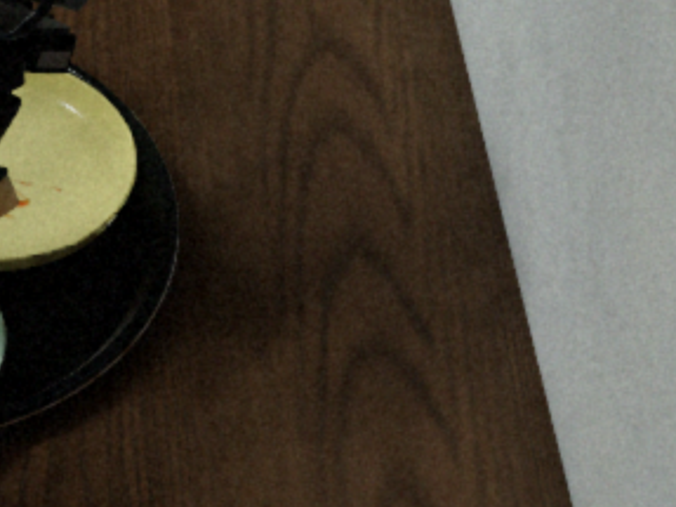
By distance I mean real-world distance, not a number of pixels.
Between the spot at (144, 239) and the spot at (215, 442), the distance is 0.17 m.
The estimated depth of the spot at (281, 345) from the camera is 1.44 m.
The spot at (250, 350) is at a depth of 1.44 m.
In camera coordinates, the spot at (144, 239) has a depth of 1.49 m.
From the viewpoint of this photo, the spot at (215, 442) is 1.39 m away.
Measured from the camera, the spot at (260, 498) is 1.36 m away.
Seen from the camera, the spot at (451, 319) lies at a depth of 1.48 m.
